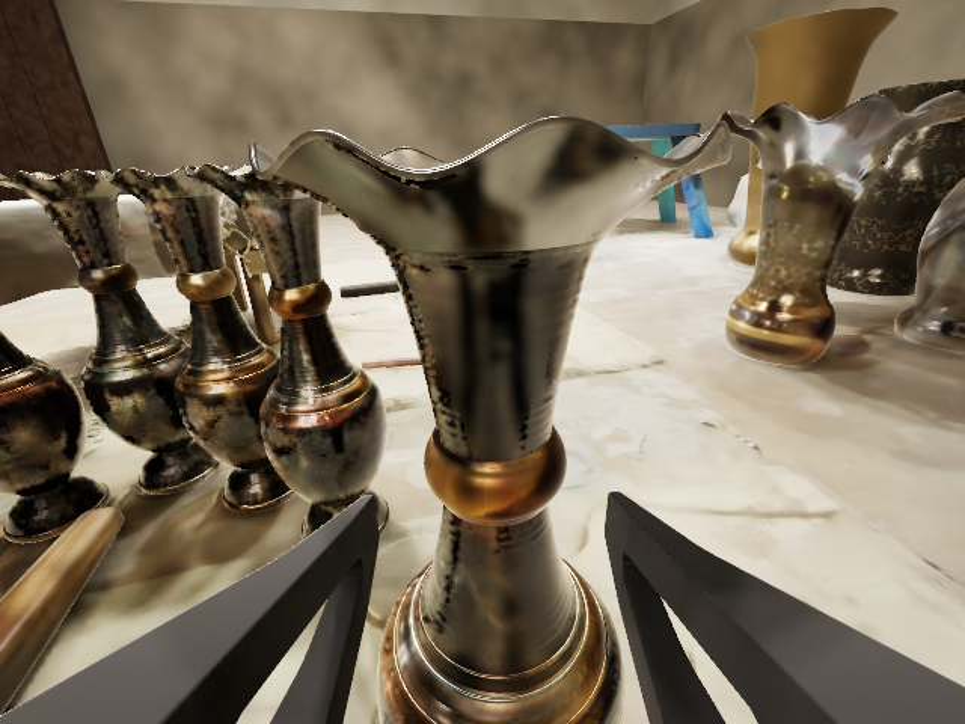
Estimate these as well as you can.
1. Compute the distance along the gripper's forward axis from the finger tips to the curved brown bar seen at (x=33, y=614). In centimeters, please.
11.9 cm
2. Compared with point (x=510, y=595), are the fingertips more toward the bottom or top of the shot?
top
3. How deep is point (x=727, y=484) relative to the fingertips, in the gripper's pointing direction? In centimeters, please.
27.2 cm
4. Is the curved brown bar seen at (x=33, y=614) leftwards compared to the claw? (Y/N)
Y
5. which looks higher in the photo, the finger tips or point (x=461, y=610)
the finger tips
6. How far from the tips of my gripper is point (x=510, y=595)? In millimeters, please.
37 mm
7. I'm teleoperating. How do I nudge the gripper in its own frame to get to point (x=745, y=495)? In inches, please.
9.9 in right, 8.1 in down and 10.1 in forward
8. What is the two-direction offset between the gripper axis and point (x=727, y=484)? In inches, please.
9.5 in right and 8.1 in down
